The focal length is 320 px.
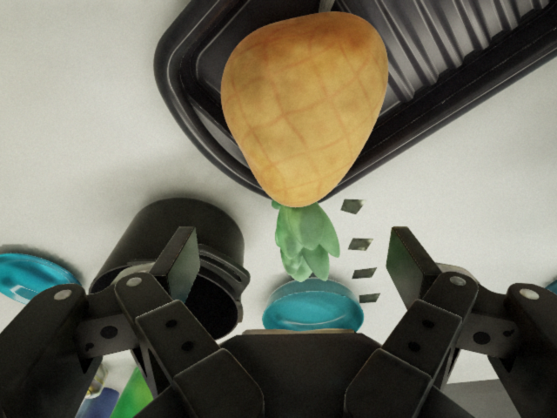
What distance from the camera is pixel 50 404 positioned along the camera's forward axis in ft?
0.256

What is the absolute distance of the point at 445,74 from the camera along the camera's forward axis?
214 millimetres

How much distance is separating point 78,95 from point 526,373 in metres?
0.284

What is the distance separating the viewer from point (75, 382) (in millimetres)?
89

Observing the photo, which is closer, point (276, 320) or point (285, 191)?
point (285, 191)

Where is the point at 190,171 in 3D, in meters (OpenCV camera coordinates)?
(-0.074, -0.031, 0.274)

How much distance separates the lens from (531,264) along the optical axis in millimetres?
339

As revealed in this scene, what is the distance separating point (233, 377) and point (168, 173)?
23.8 cm

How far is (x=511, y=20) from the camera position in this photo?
0.192m

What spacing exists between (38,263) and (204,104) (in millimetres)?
277

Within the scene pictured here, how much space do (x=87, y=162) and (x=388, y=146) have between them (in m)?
0.238

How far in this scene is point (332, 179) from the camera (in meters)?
0.172

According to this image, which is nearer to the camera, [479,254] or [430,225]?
[430,225]

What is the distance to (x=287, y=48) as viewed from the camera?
0.484 ft

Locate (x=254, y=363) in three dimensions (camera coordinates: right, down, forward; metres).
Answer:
(-0.005, 0.036, 0.075)

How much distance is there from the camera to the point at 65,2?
0.646ft

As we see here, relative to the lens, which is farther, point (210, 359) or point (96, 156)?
point (96, 156)
